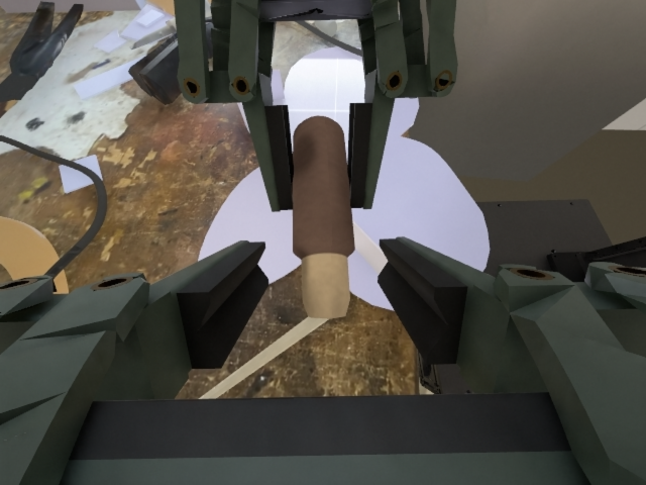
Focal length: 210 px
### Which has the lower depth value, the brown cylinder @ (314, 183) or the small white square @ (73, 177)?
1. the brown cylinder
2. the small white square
1

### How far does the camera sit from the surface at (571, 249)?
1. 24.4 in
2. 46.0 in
1

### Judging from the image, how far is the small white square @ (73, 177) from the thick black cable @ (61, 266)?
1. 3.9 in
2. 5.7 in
2

